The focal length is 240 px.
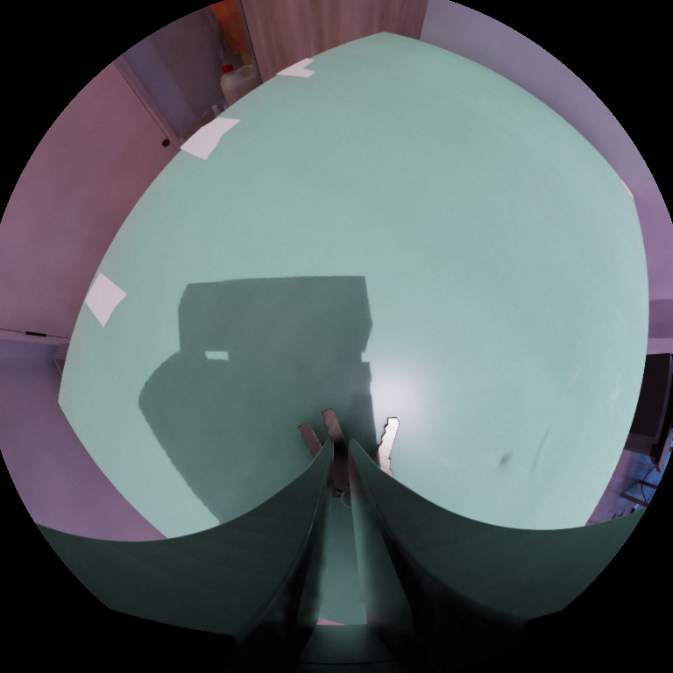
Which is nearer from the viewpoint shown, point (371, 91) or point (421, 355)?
point (421, 355)

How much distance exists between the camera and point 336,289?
116 millimetres

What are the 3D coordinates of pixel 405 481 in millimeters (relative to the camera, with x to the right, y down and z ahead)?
(35, 74, 106)

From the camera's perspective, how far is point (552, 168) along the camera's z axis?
126mm

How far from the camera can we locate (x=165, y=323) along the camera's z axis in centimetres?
11.7

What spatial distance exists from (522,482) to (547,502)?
0.045 m

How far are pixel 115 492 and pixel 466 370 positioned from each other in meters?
0.896

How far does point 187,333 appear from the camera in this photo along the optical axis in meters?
0.116

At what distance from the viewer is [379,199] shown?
121mm

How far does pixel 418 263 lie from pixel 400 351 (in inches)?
1.83

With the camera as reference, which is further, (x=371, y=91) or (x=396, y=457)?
(x=371, y=91)

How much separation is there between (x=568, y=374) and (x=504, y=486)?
3.30 inches

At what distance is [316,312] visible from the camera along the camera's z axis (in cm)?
11.5

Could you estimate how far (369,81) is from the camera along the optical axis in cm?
13.7

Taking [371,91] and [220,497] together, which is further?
[371,91]

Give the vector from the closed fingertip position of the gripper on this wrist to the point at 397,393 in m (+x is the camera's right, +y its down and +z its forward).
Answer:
(0.027, -0.023, 0.007)

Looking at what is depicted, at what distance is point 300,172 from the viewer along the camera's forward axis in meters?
0.124

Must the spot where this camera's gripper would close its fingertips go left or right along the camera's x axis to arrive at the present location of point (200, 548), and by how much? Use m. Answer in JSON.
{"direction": "left", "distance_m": 0.019}

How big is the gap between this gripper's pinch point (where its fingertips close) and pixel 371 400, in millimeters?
25

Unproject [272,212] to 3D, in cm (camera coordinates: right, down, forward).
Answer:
(-3.6, -6.9, 12.2)

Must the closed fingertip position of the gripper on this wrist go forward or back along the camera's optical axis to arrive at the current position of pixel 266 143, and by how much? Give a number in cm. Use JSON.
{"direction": "forward", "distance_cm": 2.5}

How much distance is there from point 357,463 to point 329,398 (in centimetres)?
4.3

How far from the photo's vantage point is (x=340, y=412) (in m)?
0.111

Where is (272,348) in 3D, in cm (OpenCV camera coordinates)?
(-3.1, 0.6, 11.4)

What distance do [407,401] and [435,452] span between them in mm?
33
